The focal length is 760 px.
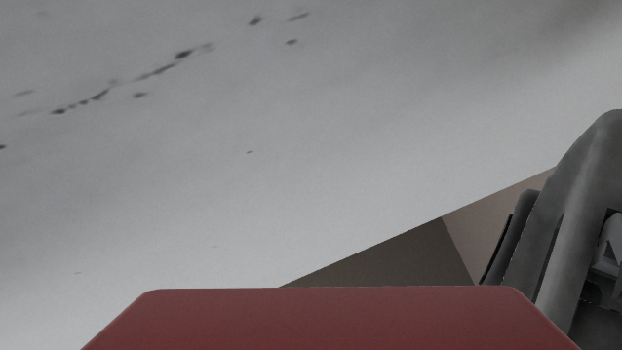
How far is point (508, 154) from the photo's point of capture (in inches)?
25.31

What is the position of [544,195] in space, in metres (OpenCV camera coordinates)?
(0.085, 0.007, 0.275)

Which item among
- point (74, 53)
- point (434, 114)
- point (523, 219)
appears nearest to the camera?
point (74, 53)

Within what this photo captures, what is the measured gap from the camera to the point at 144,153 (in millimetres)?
346

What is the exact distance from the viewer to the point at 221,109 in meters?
0.337

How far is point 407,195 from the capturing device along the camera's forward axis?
2.062 feet

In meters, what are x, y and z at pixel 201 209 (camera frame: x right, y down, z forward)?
(-0.064, 0.020, 0.449)

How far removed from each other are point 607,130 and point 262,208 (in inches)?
11.93

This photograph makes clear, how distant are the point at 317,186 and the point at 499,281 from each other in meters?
0.228

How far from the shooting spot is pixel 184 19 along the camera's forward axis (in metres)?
0.260

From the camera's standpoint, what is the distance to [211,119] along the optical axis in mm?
341

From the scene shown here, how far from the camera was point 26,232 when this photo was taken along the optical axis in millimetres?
376

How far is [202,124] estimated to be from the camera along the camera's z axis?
0.342 m

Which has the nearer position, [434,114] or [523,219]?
[523,219]

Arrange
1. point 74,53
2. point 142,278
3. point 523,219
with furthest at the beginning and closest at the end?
point 142,278 > point 523,219 > point 74,53

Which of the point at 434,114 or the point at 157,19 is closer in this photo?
the point at 157,19

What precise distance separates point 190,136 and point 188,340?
0.282 meters

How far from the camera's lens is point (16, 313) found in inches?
19.25

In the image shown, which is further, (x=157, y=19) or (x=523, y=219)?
(x=523, y=219)

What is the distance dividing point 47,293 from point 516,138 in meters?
0.366

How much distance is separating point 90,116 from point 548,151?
50.6 cm

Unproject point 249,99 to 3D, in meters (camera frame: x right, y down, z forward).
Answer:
(-0.028, -0.034, 0.339)

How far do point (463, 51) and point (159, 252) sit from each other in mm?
234
